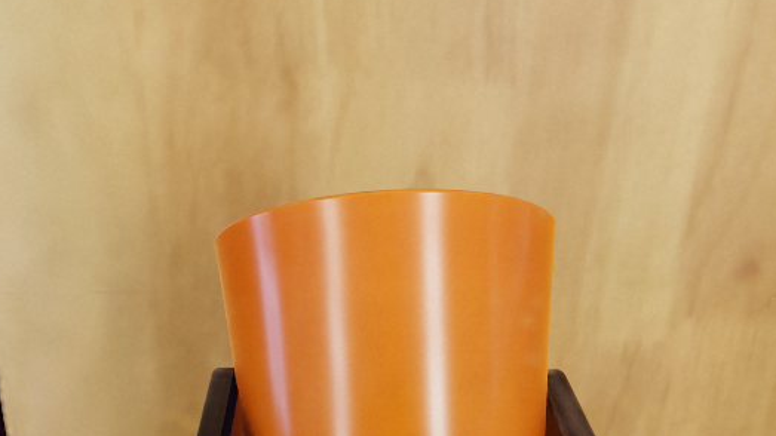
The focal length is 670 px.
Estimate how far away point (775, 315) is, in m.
0.301
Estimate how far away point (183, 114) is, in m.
0.268
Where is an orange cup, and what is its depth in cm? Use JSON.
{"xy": [371, 321], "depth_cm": 12.0}
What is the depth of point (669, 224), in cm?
28.6
